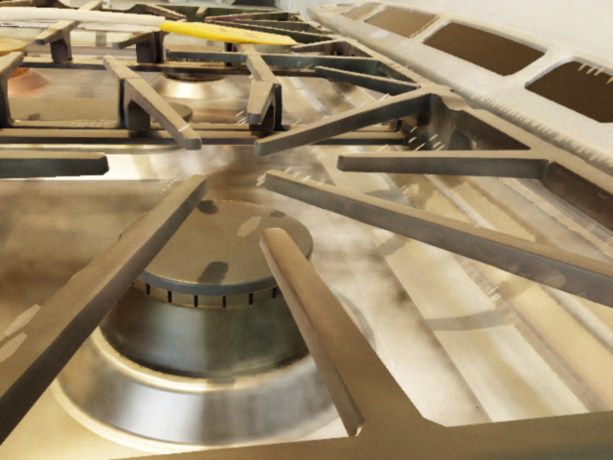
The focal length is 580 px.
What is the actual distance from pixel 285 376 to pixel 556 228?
0.473 feet

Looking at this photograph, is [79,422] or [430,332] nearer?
[79,422]

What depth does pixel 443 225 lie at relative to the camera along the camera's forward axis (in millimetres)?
161

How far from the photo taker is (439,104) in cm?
32.1

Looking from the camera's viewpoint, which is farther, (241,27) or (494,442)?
(241,27)

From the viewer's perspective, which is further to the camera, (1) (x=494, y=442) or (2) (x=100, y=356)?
(2) (x=100, y=356)

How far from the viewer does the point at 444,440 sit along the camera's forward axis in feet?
0.29

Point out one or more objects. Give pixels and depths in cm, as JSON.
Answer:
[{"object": "spatula", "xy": [19, 12], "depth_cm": 44.9}]

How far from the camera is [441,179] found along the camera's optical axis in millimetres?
337

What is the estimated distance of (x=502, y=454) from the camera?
0.09 meters

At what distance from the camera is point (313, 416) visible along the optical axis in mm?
196

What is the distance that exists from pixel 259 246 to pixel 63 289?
9.9 centimetres

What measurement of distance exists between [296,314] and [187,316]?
0.256 ft

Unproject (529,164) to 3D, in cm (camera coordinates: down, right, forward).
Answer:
(-2.5, 8.6, 22.5)

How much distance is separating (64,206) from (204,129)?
0.09m

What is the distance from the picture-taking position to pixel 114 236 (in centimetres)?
31.1

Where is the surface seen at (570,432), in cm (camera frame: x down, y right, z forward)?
(3.2, 4.1, 9.1)

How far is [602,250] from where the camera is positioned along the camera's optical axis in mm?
242
